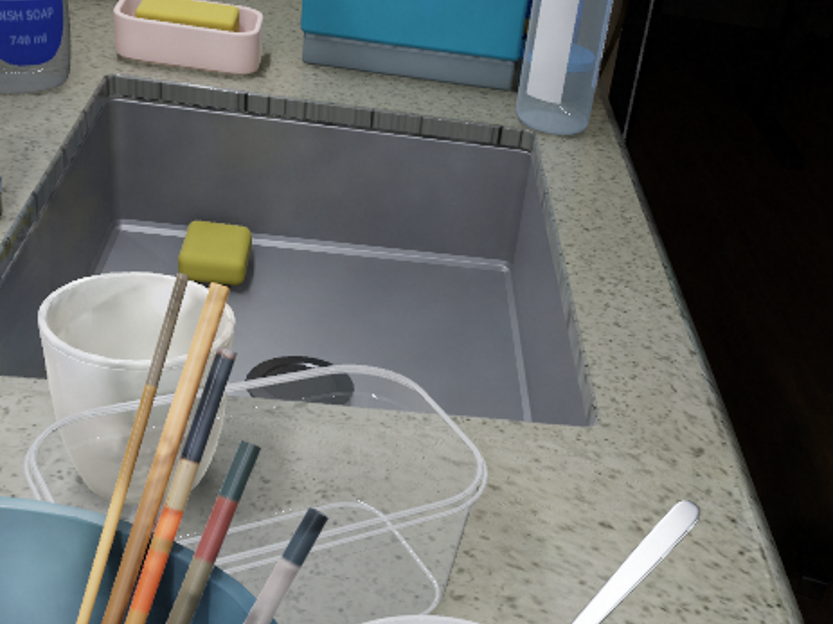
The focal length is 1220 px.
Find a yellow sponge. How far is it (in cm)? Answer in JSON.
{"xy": [207, 259], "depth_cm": 112.1}
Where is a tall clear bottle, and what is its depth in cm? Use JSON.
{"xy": [551, 106], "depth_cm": 116.8}
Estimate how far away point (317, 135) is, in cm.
117.1
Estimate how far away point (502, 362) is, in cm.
111.9
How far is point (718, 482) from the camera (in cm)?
74.6
